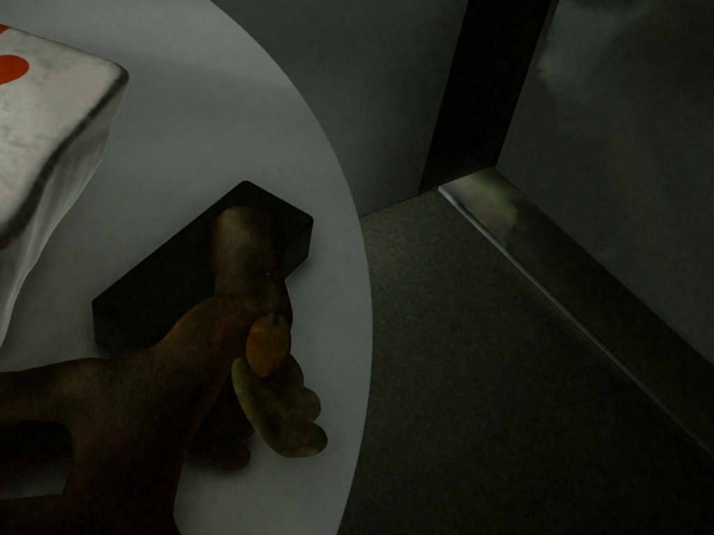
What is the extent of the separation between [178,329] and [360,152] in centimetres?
161.0

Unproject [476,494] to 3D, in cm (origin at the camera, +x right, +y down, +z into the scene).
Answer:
(22.0, 41.8, 167.8)

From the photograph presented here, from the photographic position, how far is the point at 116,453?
1.192ft

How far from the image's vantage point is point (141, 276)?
18.00 inches

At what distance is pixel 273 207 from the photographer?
50.7 cm

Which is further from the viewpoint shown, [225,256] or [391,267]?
[391,267]

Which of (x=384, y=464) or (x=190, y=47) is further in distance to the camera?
(x=384, y=464)

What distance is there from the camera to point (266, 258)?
0.43 m

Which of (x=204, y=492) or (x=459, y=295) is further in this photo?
(x=459, y=295)

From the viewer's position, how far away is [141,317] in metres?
0.44

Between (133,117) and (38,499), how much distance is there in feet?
1.04

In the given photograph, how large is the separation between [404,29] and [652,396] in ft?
2.99

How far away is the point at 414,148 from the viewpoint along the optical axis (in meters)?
2.10

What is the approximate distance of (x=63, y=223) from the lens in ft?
1.70

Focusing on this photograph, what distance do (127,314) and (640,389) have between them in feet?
5.42

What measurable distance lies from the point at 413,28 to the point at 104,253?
1.42m

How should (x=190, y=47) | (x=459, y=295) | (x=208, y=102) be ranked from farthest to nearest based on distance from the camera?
(x=459, y=295)
(x=190, y=47)
(x=208, y=102)

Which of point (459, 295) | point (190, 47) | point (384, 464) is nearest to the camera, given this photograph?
point (190, 47)

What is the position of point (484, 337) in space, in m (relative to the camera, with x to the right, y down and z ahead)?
(0.274, 0.150, 1.952)

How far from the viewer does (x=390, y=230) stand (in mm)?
2140

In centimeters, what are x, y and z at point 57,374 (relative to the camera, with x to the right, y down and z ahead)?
(-12.2, 4.4, 37.1)

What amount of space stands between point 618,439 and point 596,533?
22.7cm

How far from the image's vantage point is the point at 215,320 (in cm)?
40.2
